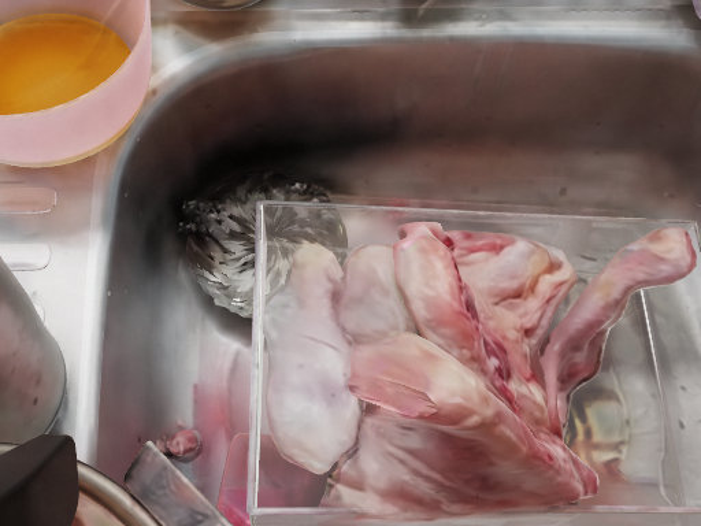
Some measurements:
Prompt: Compare the depth of the pink raw chicken at (456, 345) and the pink raw meat at (581, 351); which is closer to the camera?
[A] the pink raw meat
[B] the pink raw chicken
Response: [B]

Prompt: Compute the depth of pixel (100, 223) in camera coordinates.
[A] 409mm
[B] 854mm
[C] 94mm
[D] 196mm
Response: [A]

Prompt: What's the z-distance of the food scrap at (181, 447) from the camera?
[A] 473mm
[B] 964mm
Response: [A]

